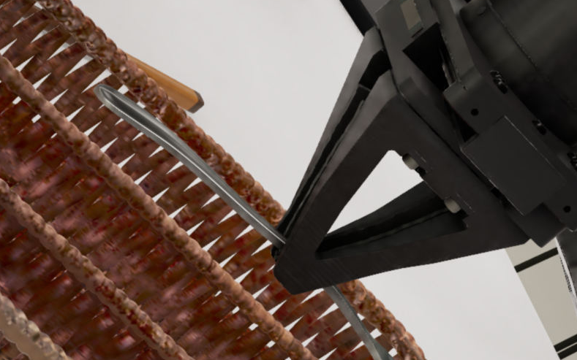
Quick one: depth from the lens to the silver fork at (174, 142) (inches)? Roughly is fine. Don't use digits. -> thirty-eight inches
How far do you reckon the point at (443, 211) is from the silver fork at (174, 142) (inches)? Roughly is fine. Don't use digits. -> four inches
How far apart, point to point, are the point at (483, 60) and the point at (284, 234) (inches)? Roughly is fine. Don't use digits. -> four inches
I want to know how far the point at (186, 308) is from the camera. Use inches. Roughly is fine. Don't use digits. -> forty-two inches
